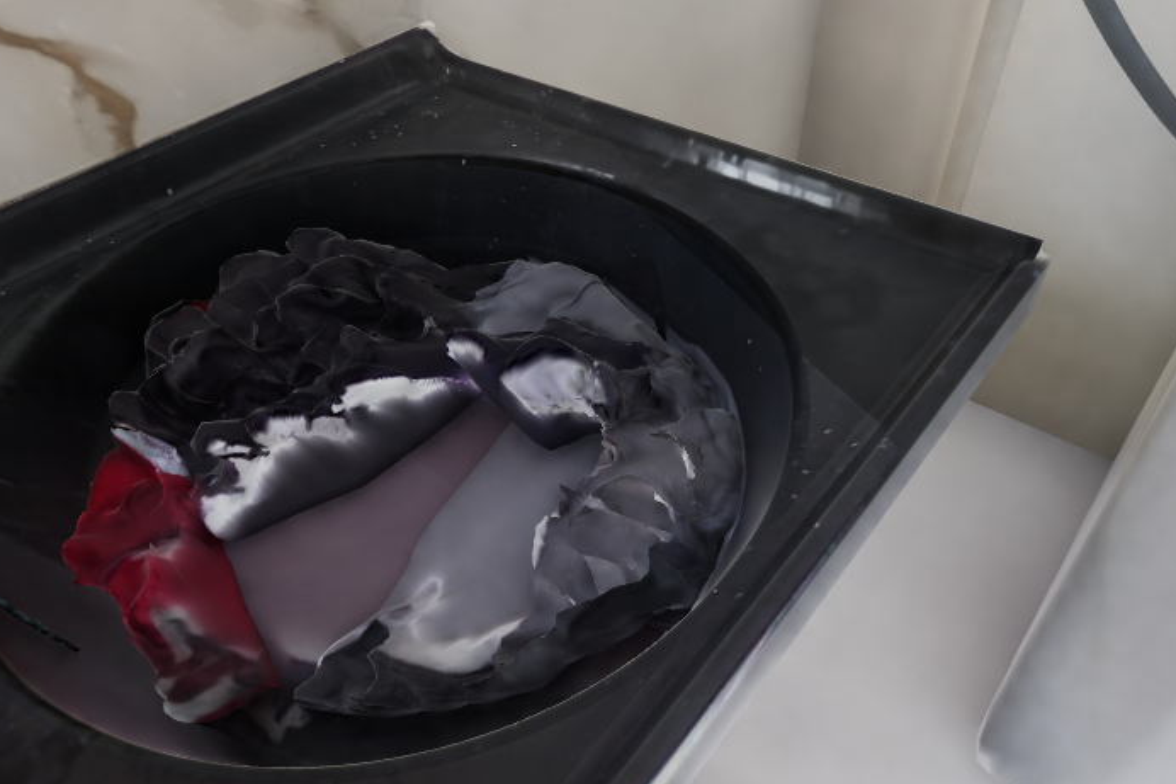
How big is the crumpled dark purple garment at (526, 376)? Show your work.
Physical span ≈ 12.4 cm
Edges: (445, 352), (635, 408)
Span in the image = √((635 - 445)² + (408 - 352)²) = 198 px
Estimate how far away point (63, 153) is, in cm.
59.4
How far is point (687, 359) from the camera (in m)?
0.600
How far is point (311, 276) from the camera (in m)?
0.573
